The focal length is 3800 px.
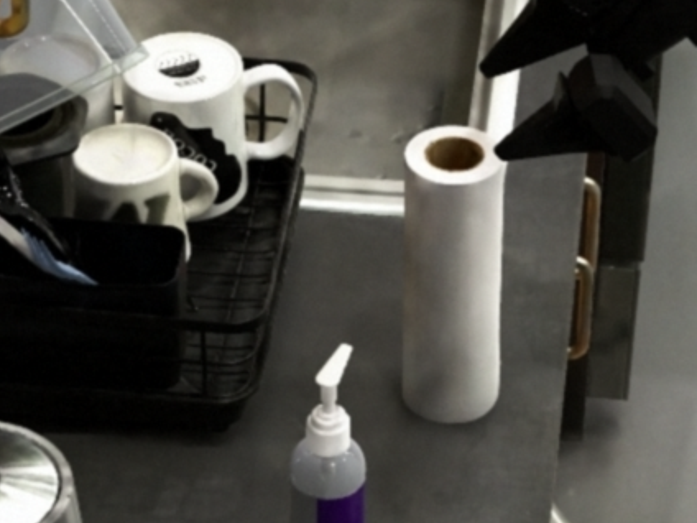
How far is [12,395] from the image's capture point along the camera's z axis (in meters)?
2.567

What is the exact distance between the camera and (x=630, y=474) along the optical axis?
387.3cm

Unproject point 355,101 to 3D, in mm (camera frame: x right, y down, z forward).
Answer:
(6, -132, 3127)

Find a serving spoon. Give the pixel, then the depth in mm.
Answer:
(5, 189), 2520 mm

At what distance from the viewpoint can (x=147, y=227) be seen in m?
2.515

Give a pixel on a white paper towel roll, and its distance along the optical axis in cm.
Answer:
(449,191), 248.0 cm

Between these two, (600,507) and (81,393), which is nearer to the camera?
(81,393)

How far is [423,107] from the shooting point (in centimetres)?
311.6

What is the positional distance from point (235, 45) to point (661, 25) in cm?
89.8

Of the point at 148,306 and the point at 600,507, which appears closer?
the point at 148,306

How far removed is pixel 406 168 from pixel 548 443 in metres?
0.227

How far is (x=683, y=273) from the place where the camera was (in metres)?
4.135

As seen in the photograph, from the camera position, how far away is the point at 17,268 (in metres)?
2.558

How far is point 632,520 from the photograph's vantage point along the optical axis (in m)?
3.818

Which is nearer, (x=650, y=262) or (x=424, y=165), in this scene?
(x=424, y=165)

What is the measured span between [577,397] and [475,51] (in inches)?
29.61

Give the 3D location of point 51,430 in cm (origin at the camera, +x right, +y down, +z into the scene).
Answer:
(-20.2, 11.5, 259.4)

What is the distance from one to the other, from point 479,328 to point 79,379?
27.0 cm

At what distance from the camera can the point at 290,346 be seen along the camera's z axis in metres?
2.667
